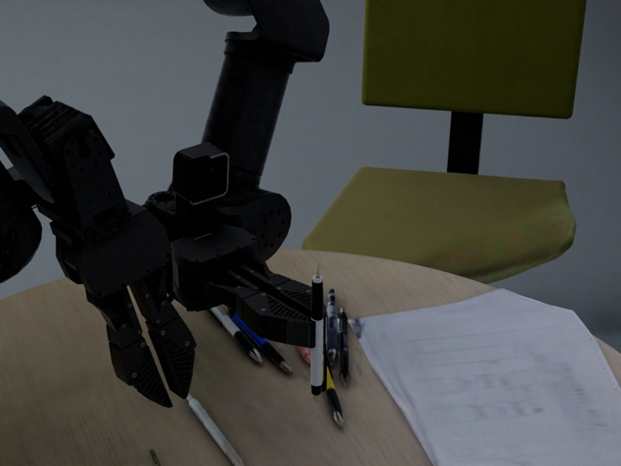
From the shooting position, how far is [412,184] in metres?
2.405

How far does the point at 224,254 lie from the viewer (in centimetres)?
123.3

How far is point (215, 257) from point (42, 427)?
0.775ft

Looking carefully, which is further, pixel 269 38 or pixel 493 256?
pixel 493 256

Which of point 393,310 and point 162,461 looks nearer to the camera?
point 162,461

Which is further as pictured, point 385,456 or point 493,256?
point 493,256

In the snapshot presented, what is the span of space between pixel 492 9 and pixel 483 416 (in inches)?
46.89

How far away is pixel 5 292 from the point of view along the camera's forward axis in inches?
115.56

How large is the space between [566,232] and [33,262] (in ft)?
4.508

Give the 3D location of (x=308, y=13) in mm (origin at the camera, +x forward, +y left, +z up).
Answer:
(1362, 2, 232)

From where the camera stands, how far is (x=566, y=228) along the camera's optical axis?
2.260 metres

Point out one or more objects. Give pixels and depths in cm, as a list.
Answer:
- black pen [345,374]: 131.7 cm
- pale grey-white pen [206,417]: 124.7 cm
- white pen barrel [317,361]: 117.1 cm

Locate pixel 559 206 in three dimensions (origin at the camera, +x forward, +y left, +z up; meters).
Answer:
(2.336, -0.452, 0.049)

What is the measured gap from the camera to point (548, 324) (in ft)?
4.660

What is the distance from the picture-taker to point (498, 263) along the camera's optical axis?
2.143 metres

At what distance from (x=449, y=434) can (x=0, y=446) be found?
0.427 metres

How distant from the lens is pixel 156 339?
1.127 metres

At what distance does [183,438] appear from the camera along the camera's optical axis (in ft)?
4.040
